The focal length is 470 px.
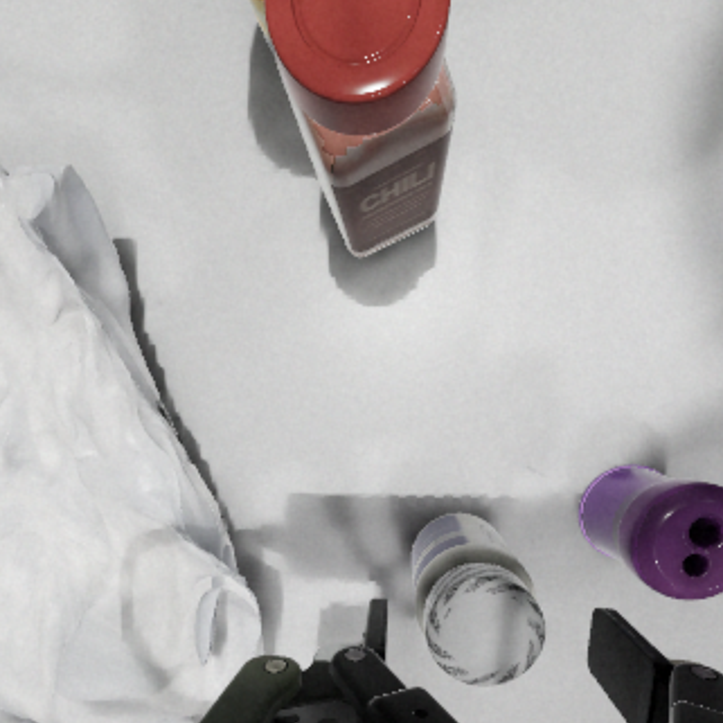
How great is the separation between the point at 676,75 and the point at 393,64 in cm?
16.9

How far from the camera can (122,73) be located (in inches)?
10.29

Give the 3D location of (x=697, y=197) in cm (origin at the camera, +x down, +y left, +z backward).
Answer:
(-6.1, -14.6, -23.2)

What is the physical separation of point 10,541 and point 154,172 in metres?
0.198

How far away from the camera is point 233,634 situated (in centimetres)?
18.7

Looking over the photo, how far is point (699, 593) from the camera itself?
0.154m

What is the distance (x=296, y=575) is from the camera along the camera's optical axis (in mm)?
224

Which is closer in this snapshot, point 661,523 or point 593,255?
point 661,523

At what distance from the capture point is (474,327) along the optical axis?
0.764ft

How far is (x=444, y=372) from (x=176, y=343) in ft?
0.431

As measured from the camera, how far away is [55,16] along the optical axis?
0.876 ft

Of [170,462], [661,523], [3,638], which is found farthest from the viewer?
[3,638]

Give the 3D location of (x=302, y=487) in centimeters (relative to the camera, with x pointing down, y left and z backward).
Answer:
(7.0, 2.9, -23.0)

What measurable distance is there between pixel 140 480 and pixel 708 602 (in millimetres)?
273

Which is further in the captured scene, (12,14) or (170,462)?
(12,14)

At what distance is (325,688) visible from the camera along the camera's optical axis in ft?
0.302

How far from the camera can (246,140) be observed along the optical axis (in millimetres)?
253
